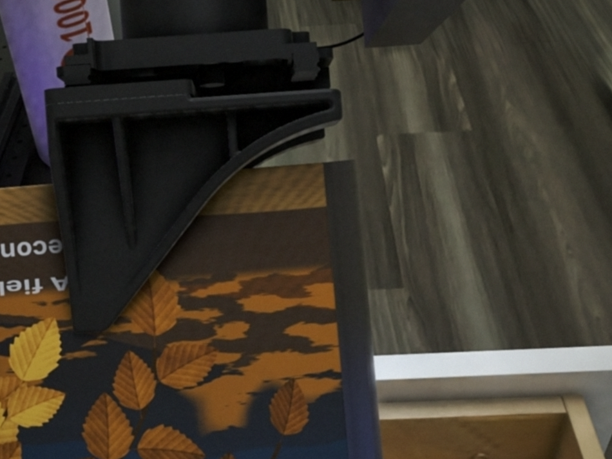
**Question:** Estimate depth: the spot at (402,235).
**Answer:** 1.793 m

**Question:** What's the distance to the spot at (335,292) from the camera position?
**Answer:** 0.312 m

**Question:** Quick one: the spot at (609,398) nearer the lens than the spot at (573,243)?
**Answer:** Yes

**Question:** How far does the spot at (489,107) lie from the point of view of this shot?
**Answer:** 2.123 m

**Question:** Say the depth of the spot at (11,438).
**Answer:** 0.303 m

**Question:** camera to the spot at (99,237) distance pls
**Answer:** 0.299 m

